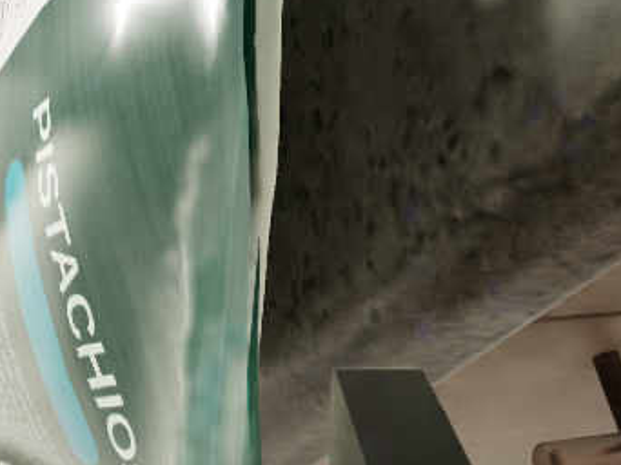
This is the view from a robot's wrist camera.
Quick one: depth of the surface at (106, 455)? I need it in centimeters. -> 13.4 centimeters
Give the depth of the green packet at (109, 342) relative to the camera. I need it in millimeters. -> 125 millimeters
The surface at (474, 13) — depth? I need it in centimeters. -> 13.1 centimeters
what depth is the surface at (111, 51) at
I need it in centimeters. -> 11.3 centimeters
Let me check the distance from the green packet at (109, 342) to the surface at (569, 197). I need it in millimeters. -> 59 millimeters
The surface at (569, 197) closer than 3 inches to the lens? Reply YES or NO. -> NO
